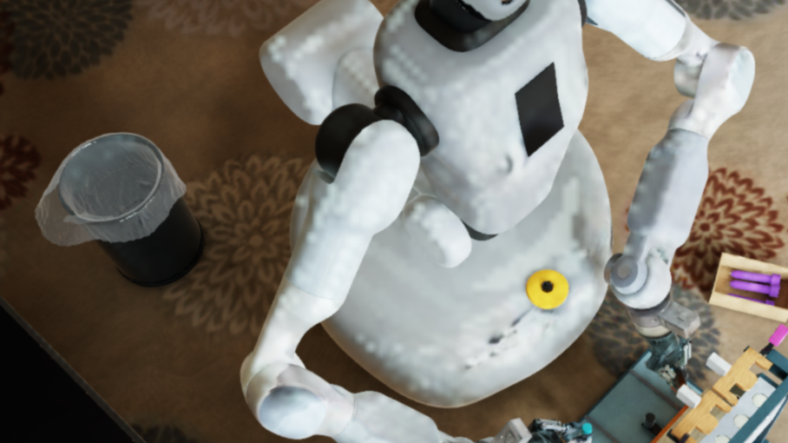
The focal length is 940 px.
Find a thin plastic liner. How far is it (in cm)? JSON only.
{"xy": [69, 219], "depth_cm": 177.3}
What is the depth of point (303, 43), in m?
1.59
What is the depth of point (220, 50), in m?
2.29
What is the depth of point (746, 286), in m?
1.85
